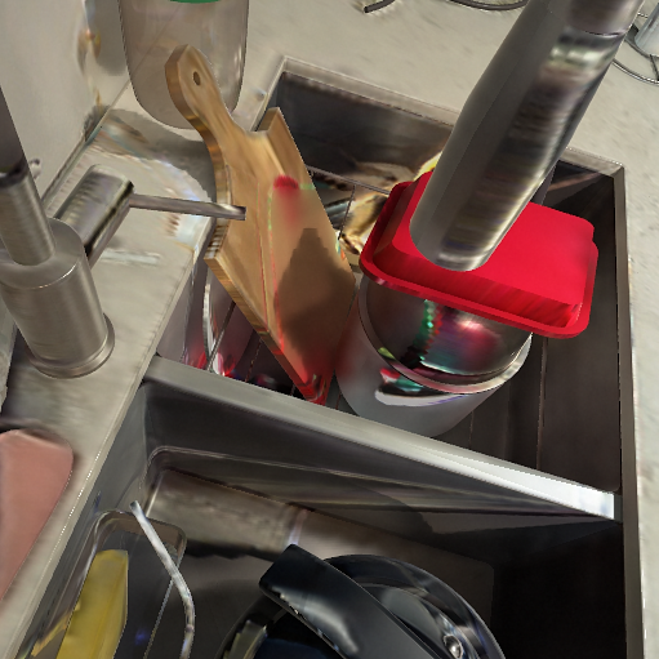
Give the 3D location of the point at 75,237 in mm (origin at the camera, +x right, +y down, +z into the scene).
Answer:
(-148, -53, 342)

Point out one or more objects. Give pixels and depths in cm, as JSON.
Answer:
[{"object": "wooden cutting board", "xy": [295, 235], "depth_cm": 62.7}, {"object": "thin curved rod", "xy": [172, 570], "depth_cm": 40.0}, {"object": "container", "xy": [405, 410], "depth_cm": 62.8}, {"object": "yellow sponge", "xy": [102, 584], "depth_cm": 38.6}]

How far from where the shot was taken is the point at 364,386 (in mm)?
644

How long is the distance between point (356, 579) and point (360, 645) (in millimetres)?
63

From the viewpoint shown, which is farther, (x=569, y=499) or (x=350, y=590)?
(x=569, y=499)

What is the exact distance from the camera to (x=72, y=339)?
1.246ft

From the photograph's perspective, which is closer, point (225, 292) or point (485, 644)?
point (485, 644)

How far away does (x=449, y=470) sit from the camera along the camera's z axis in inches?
17.88

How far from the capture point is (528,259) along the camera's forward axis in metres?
0.501

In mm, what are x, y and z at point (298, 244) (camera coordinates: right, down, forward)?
(-33, -92, 633)

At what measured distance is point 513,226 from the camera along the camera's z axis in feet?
1.698

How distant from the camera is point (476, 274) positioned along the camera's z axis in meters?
0.483

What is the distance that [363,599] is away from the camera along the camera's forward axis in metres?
0.391

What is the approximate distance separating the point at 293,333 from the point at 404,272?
172mm

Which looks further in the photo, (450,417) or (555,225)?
(450,417)

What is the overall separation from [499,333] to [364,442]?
6.55 inches

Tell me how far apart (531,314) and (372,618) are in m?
0.275

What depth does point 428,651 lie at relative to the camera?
0.381 m
